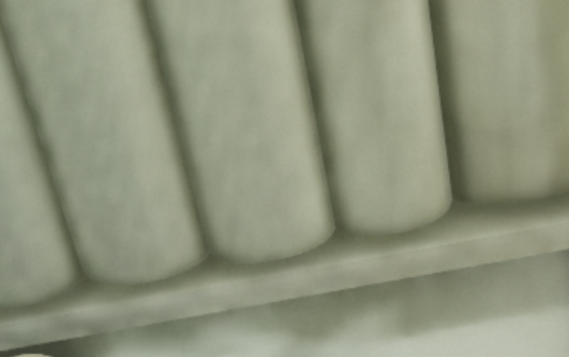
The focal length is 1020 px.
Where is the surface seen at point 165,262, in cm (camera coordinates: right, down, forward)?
(-1.2, 0.9, 10.6)

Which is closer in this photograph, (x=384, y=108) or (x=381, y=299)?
(x=384, y=108)

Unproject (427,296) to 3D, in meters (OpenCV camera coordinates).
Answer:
(0.018, 0.015, 0.131)

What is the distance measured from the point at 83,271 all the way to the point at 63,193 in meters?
0.011

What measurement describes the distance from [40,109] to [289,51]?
25 mm

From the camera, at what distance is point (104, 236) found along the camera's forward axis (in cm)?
10.4

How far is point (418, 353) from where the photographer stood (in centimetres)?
13.4

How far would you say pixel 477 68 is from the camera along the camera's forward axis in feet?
0.326

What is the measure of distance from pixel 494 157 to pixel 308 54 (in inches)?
0.86

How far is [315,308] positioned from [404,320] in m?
0.012

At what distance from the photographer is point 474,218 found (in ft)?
0.351

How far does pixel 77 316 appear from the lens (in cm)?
10.6

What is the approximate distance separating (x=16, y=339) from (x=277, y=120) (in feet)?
0.121

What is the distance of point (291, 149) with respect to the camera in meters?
0.100

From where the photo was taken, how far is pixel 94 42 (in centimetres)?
9.4

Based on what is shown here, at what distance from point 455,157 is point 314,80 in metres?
0.017

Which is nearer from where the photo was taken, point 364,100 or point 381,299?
point 364,100

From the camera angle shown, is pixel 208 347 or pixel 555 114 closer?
pixel 555 114

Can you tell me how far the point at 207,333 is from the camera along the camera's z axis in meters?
0.132

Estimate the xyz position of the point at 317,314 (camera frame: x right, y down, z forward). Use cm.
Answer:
(0.4, 1.7, 13.1)

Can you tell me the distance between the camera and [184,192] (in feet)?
0.342
